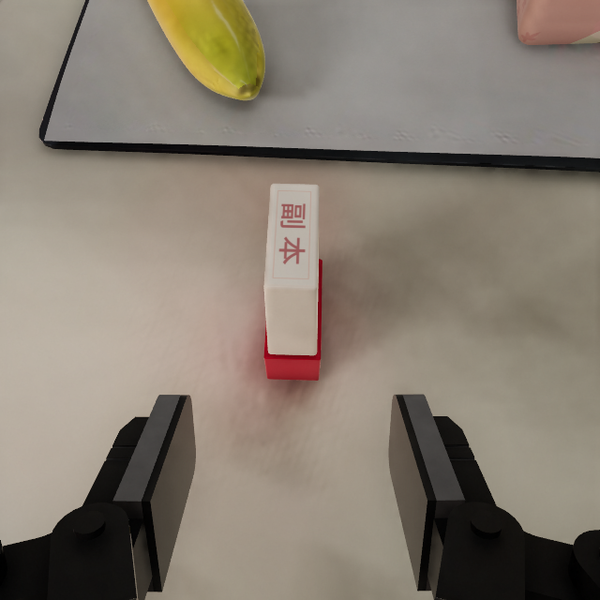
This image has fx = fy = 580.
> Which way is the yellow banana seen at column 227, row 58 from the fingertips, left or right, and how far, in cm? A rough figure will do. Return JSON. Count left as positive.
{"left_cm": 3}
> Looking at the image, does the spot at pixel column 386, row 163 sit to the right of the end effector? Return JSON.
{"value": true}
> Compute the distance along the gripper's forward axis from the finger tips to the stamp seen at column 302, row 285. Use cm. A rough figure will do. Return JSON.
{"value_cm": 2}
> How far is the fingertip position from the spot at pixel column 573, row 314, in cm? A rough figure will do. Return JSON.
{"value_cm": 13}
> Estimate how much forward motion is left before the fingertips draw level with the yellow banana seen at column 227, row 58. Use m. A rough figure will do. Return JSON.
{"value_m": 0.13}
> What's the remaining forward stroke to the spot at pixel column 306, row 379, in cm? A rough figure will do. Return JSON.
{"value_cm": 6}
